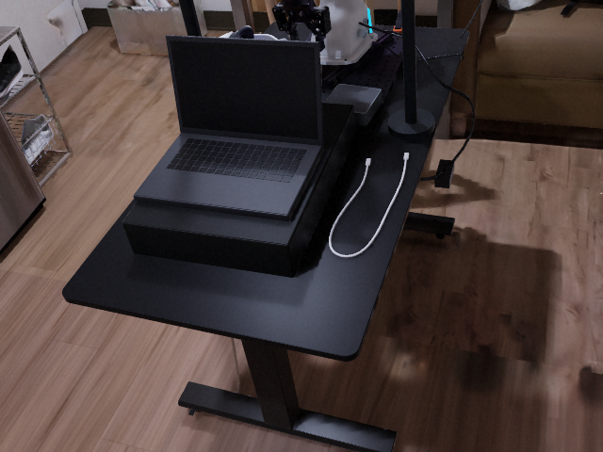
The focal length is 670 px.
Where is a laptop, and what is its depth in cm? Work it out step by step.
Location: (236, 139)
Opposite edges: (223, 212), (246, 38)
Apparent size = √((246 − 223)² + (212 − 38)²) = 176 px
True size ≈ 35.9 cm
Depth = focal length × true size / apparent size = 670 × 35.9 / 176 = 136.7 cm
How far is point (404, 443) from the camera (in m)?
1.805
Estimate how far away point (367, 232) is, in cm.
136.3
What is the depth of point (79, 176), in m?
2.938
